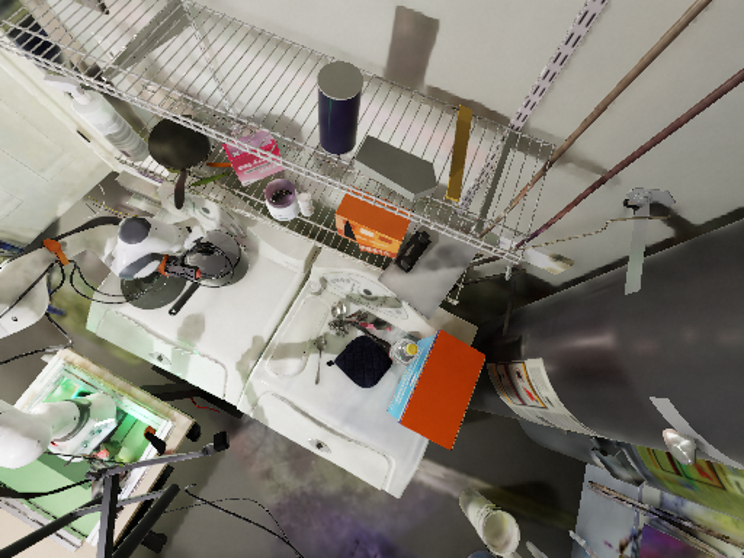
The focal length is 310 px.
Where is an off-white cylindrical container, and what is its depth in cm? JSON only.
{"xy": [503, 529], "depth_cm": 160.9}
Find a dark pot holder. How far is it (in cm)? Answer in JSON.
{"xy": [374, 366], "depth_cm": 116.5}
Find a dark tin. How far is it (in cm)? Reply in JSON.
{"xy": [332, 90], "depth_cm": 50.0}
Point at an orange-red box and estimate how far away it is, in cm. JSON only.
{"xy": [445, 397], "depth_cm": 88.6}
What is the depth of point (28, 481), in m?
1.09
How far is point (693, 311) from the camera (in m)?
0.53
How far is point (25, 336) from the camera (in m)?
1.92
